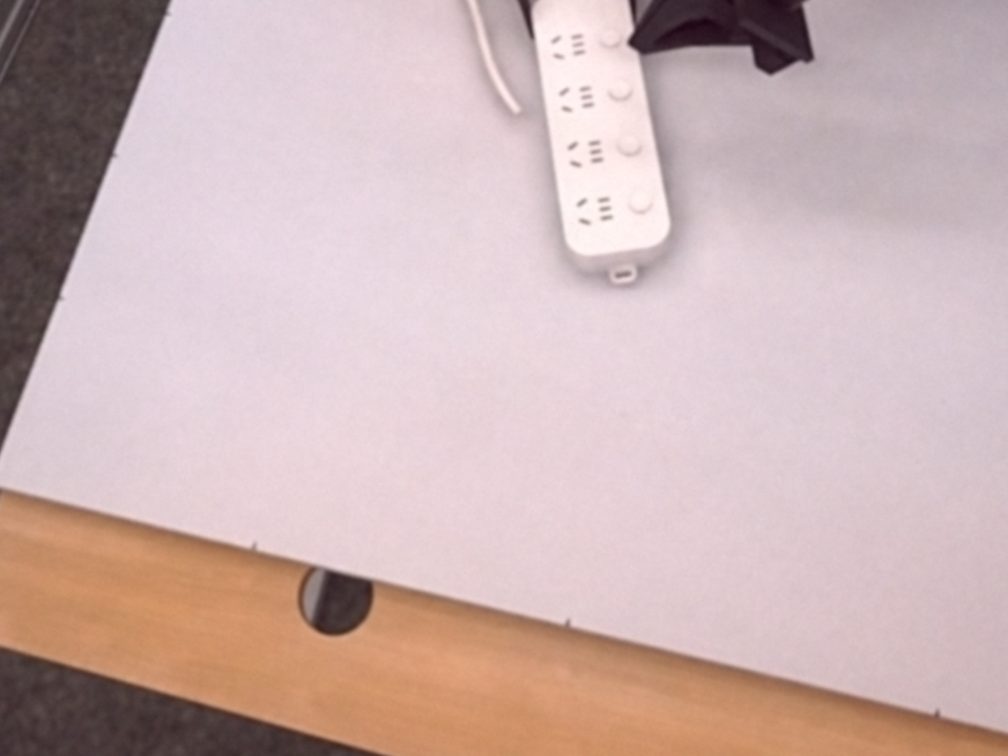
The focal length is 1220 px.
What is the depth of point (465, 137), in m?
0.863
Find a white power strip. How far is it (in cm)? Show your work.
Location: (615, 210)
Endpoints: (549, 138), (650, 122)
Span in the image = √((650 - 549)² + (138 - 122)²) = 102 px
Physical span ≈ 6.7 cm
Distance from the camera = focal length × physical span / span in the image = 1220 × 6.7 / 102 = 80.1 cm
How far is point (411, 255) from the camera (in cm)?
83.3
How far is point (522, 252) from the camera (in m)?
0.820
